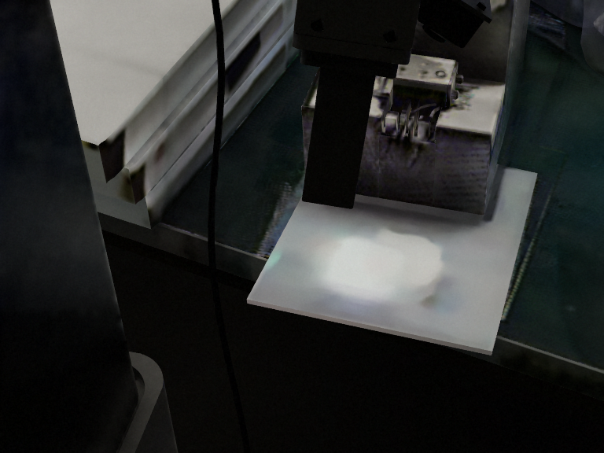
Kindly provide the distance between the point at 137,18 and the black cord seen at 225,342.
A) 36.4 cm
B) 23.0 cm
B)
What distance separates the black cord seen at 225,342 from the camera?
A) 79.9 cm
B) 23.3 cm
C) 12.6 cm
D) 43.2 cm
A)
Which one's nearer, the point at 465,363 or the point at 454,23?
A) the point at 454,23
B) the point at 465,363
A)
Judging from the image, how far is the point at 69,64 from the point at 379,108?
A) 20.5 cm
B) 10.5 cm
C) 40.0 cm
A)
